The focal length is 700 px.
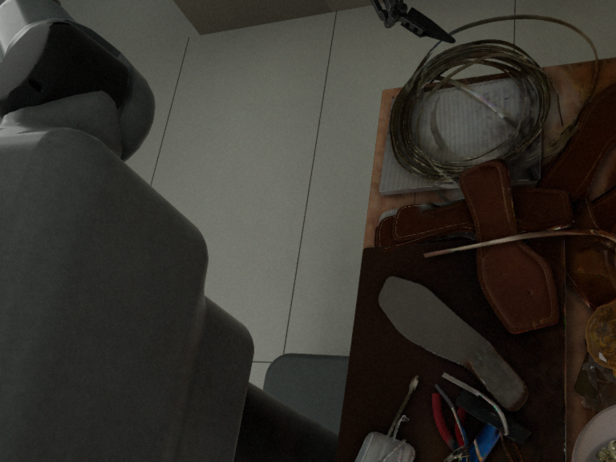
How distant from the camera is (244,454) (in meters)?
0.806

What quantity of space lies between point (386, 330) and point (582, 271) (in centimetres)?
26.5

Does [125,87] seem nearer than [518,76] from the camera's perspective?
Yes

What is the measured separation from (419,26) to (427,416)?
46.2cm

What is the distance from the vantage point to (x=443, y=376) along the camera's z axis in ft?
2.854

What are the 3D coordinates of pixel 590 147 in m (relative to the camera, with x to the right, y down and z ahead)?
(0.392, -0.115, 0.964)

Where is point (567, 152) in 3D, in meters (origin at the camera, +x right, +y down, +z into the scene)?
(0.362, -0.109, 0.971)

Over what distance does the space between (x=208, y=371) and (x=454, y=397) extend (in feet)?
1.086

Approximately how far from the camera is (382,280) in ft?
3.159

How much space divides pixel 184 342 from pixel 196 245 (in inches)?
3.50

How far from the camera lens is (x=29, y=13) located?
0.693m

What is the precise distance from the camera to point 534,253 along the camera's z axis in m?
0.888

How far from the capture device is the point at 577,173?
951 millimetres

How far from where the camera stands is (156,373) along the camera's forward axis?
57.8 cm

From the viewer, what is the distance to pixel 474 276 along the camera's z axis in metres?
0.917

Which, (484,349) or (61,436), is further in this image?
(484,349)

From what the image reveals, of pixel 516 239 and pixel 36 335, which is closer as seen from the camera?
pixel 36 335
